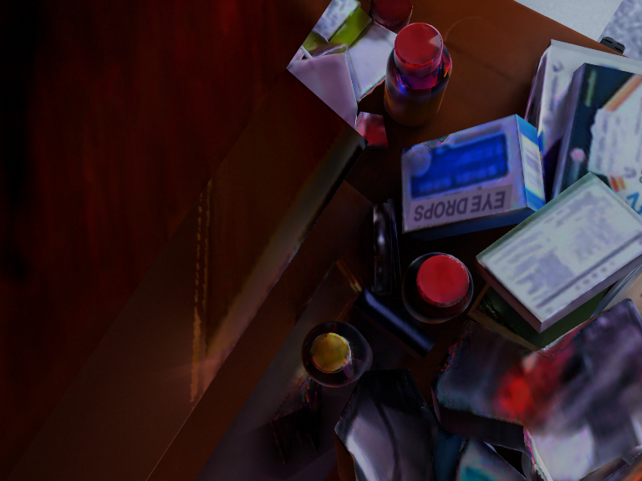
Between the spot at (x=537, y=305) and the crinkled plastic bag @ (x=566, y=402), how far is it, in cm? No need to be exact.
6cm
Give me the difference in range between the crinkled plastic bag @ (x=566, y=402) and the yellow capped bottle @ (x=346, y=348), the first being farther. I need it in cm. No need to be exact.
8cm
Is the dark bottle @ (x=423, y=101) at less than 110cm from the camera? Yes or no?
Yes
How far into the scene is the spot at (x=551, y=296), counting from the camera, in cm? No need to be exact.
40cm
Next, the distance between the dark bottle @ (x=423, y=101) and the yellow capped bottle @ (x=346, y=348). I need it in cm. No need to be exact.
20cm
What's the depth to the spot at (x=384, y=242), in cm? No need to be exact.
49cm
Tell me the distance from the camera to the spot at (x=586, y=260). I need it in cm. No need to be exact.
40cm
